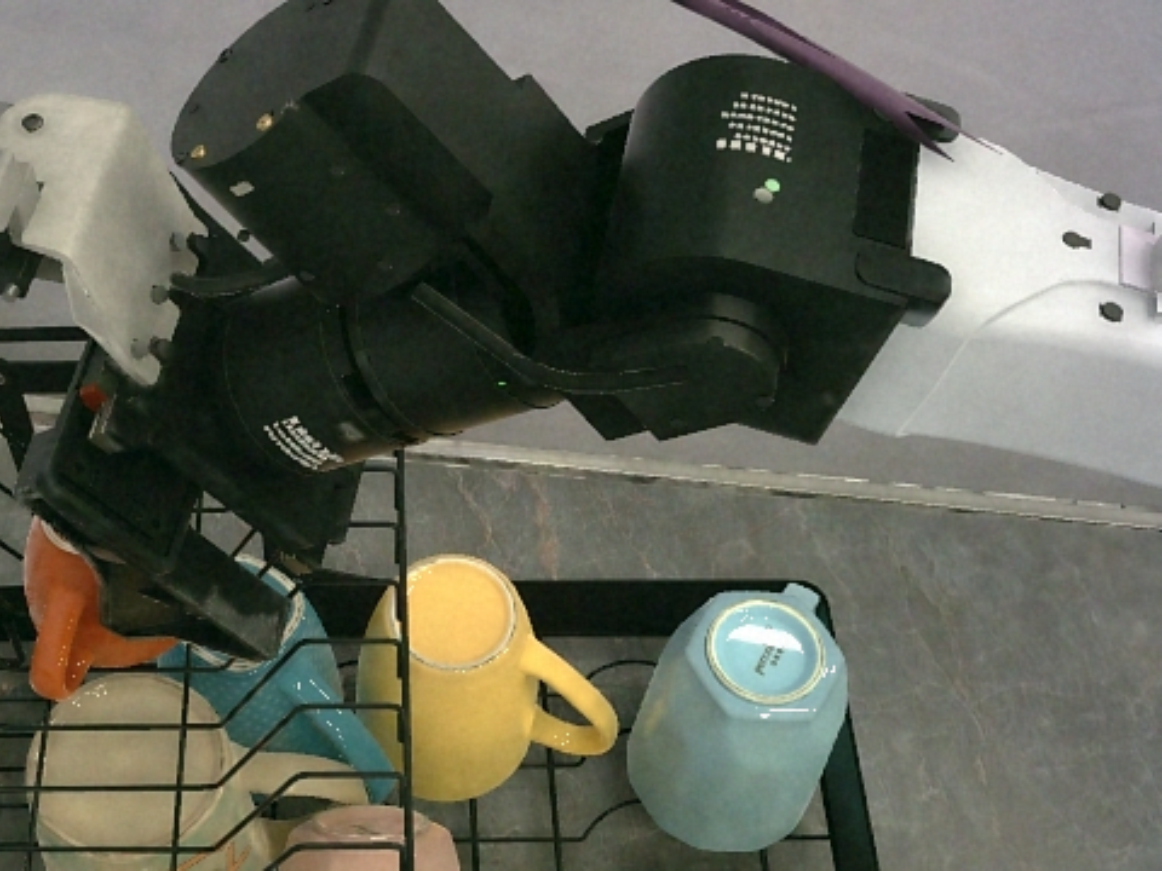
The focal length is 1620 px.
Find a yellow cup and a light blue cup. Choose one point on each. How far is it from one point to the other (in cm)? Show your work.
Yellow cup: pixel (470, 666), depth ≈ 65.0 cm
Light blue cup: pixel (710, 719), depth ≈ 64.2 cm
Difference across the image ≈ 9.7 cm
Depth difference = 65.0 − 64.2 = 0.8 cm
Total distance = √(difference across the image² + depth difference²) = √(9.7² + 0.8²) = 9.7 cm
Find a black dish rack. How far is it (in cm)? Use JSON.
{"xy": [8, 620], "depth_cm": 75.7}
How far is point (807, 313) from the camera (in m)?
0.357
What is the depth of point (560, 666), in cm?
67.8
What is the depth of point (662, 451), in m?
0.922
